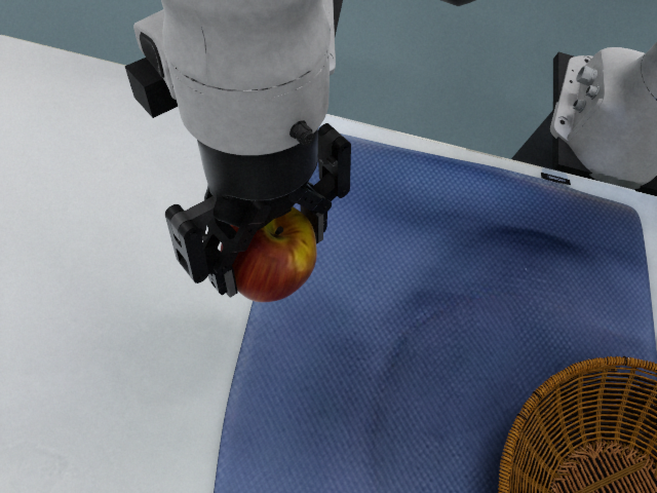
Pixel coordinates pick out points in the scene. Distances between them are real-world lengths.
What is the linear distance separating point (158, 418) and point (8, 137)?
1.068 ft

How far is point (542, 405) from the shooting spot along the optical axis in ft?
1.911

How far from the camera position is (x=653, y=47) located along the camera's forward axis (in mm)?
734

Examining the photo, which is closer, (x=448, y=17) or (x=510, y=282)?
(x=510, y=282)

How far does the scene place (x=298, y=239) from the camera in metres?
0.462

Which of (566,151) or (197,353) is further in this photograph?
(566,151)

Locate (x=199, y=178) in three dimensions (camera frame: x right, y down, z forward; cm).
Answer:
(-13.5, -7.2, 65.3)

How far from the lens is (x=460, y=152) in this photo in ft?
2.409

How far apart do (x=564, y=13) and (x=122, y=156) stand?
5.966 feet

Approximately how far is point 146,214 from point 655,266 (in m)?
0.574

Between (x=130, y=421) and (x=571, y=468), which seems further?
(x=571, y=468)

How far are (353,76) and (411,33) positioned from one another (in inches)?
10.32

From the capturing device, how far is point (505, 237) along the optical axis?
2.263 ft

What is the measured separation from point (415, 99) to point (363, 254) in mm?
1204

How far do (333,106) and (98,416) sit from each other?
4.207 ft

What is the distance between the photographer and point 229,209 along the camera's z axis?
1.322 ft

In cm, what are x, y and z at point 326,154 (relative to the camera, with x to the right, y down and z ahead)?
(-0.1, -6.6, 44.5)

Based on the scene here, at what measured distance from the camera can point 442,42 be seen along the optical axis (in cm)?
186.6

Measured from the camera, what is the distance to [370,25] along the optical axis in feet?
6.026

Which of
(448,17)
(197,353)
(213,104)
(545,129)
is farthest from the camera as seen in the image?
(448,17)

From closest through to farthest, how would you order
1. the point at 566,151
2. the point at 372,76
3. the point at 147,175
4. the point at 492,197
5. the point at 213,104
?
the point at 213,104 → the point at 147,175 → the point at 492,197 → the point at 566,151 → the point at 372,76

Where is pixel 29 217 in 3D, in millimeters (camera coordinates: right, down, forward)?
(-289, -28, 600)

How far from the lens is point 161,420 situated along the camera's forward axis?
54.7cm
